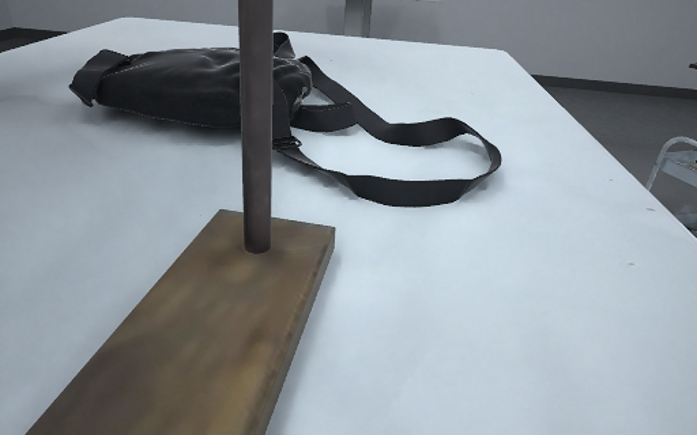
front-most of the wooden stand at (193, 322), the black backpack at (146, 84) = The wooden stand
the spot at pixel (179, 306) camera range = 23.4 cm
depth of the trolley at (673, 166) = 154.8 cm
